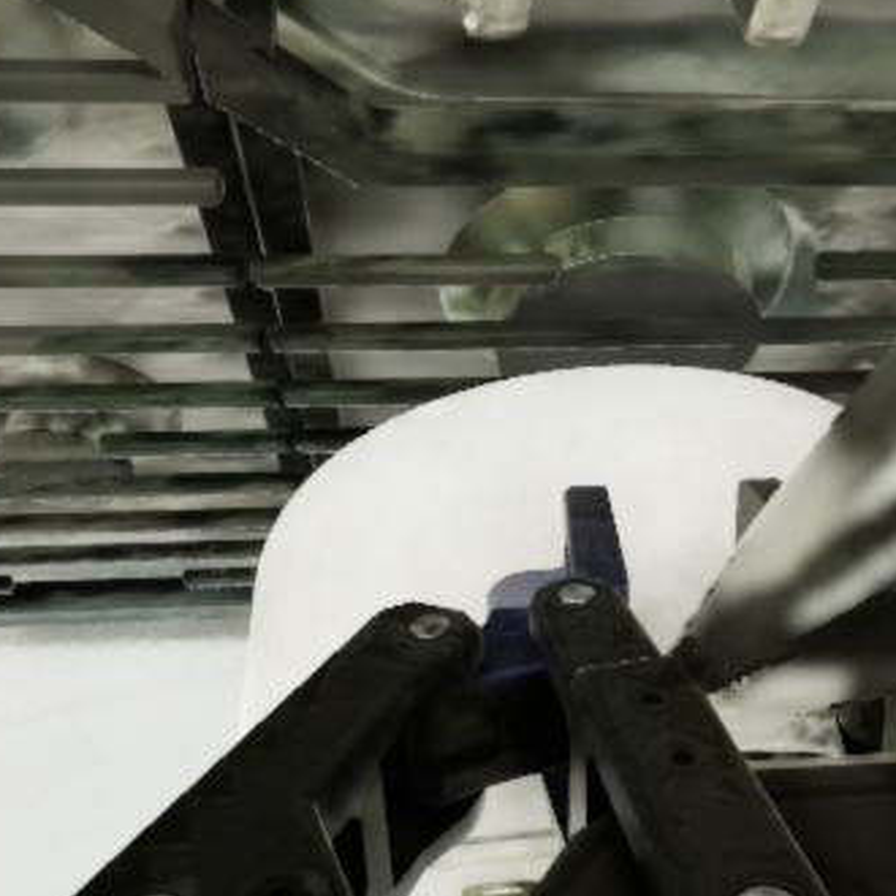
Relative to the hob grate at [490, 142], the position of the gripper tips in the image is lower.
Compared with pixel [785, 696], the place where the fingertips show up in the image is higher.
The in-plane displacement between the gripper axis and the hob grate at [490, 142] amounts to 3 cm left and 6 cm up.
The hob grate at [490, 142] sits 26 cm from the camera.
